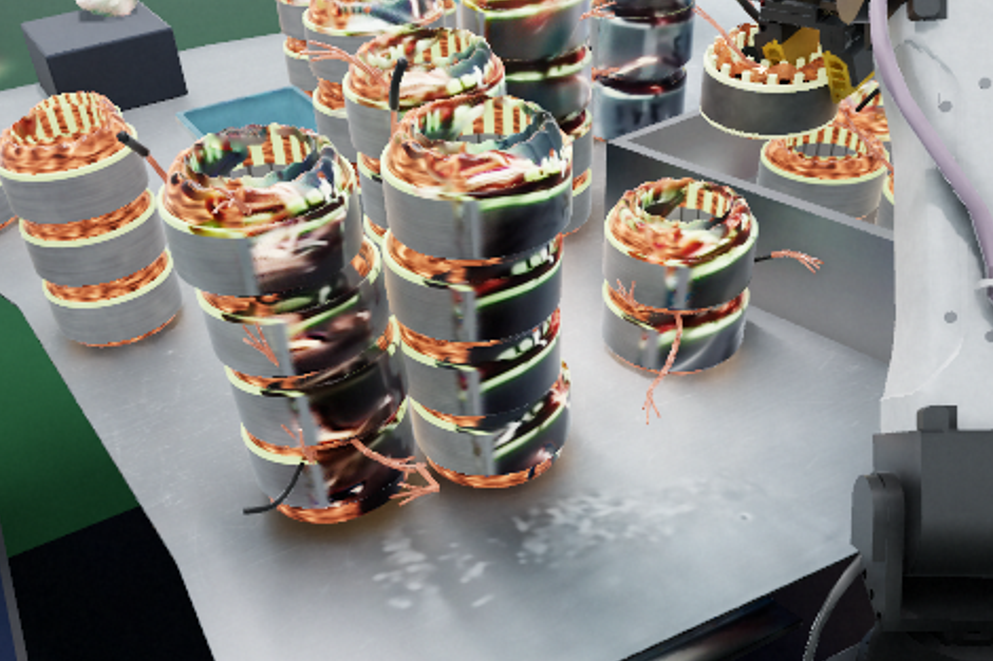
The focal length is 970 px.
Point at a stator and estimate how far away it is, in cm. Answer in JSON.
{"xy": [522, 376], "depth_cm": 61.6}
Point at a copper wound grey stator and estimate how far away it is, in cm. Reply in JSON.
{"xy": [787, 96], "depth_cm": 75.9}
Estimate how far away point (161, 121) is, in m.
1.256
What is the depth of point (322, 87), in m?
0.792
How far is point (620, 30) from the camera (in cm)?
100.5
